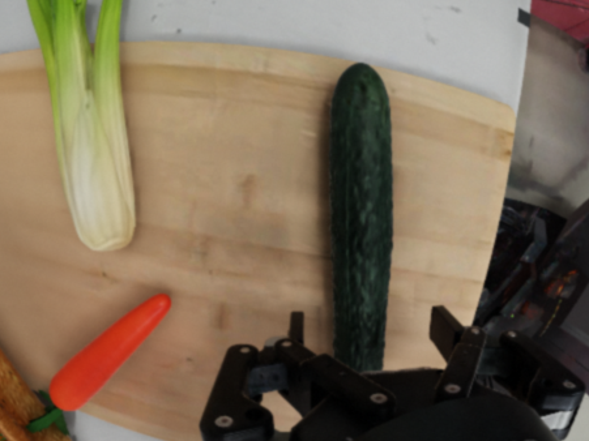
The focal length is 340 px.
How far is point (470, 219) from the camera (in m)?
0.241
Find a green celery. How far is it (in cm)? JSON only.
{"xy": [97, 131], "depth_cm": 18.8}
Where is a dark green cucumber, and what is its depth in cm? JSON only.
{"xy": [357, 222], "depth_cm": 19.7}
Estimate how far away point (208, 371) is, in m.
0.254
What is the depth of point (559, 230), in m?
0.743
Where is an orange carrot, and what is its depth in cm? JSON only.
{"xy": [114, 345], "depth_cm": 21.9}
